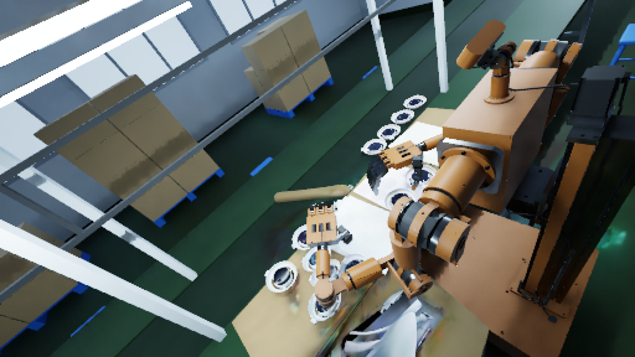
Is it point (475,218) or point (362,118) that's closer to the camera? Point (475,218).
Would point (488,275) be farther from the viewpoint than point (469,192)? Yep.
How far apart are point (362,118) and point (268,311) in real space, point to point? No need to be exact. 145 cm.
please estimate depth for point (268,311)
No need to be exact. 107 cm.
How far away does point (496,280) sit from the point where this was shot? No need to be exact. 115 cm.
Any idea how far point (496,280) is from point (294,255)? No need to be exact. 96 cm.
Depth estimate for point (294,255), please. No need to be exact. 122 cm.
